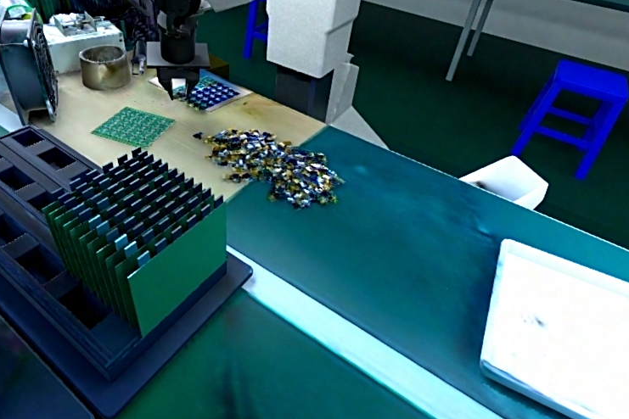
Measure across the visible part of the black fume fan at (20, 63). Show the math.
Real size ≈ 18.7 cm
Opposite edges: (5, 9), (33, 110)
Size in pixels = √((33 − 5)² + (110 − 9)²) = 105 px
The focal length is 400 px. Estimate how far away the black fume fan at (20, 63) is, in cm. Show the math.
Distance = focal length × real size ÷ size in pixels = 400 × 18.7 ÷ 105 = 71.2 cm
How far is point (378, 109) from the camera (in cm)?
240.6
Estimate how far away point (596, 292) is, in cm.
53.9
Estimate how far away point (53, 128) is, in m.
0.724
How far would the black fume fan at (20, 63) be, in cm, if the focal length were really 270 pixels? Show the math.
Distance = focal length × real size ÷ size in pixels = 270 × 18.7 ÷ 105 = 48.1 cm
